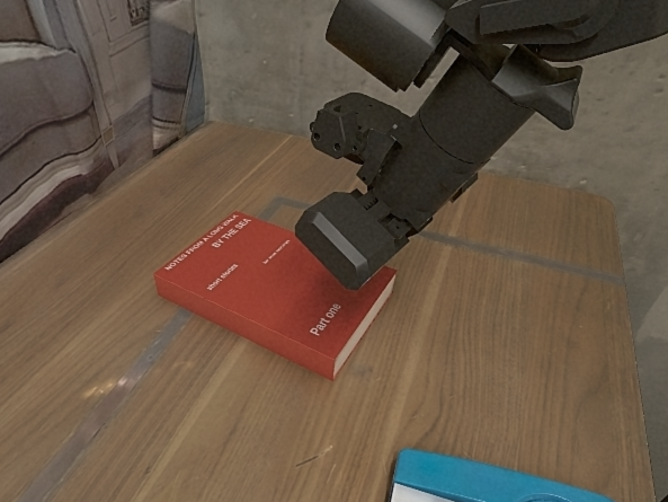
How long would a straight line from the red book at pixel (237,270) to the spot at (609,263) be?
[A] 49.2cm [B] 26.8cm
-> A
Determine whether the spot at (29,422) is located at a distance greater than 20cm from the camera.
[A] Yes [B] No
-> A
As seen in the photo, which lies farther from the camera: the red book at pixel (237,270) or the spot at (210,428)?
[A] the red book at pixel (237,270) [B] the spot at (210,428)
-> A
Estimate, in the real 3D scene, the distance from the spot at (210,428) to the spot at (468,62).
[A] 53.2cm [B] 24.5cm [C] 16.6cm [D] 36.1cm
-> D
Depth to the spot at (168,485), please.
[A] 38.3cm [B] 25.3cm
-> A
distance camera the spot at (468,62)
[A] 15.9cm [B] 28.0cm
-> B
Between the spot at (54,58) and the spot at (566,328), what's the distance?
[A] 70.5cm [B] 46.1cm [C] 108.0cm [D] 165.4cm
-> A
